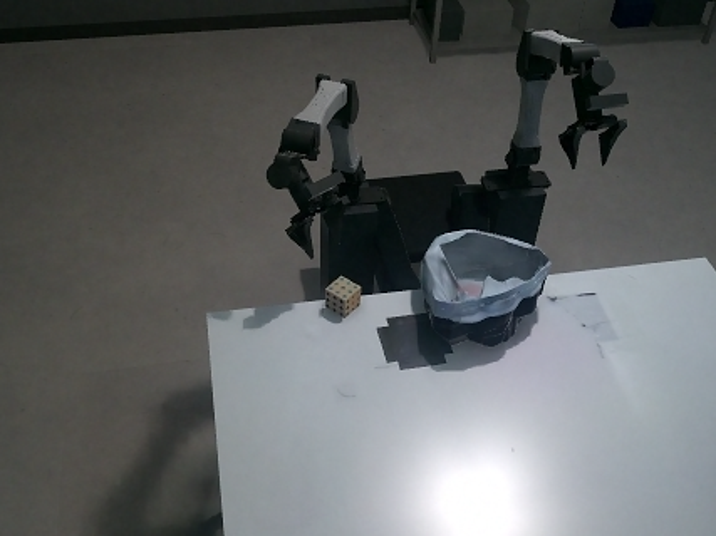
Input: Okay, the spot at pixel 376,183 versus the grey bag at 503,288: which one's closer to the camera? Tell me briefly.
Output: The grey bag at 503,288 sits closer.
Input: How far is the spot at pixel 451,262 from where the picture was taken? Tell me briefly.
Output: Around 6.2ft.
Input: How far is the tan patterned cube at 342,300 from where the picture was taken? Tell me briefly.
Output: Roughly 5.8ft.
